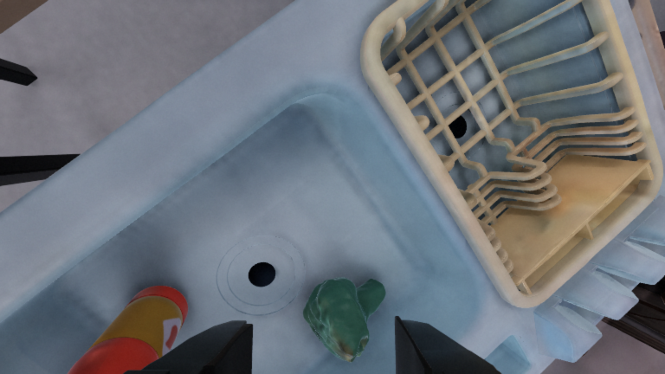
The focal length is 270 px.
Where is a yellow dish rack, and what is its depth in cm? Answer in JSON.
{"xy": [541, 234], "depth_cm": 17.0}
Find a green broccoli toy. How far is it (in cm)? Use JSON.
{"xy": [338, 328], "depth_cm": 15.2}
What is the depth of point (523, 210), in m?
0.190
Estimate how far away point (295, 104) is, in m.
0.167
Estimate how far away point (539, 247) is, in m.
0.165
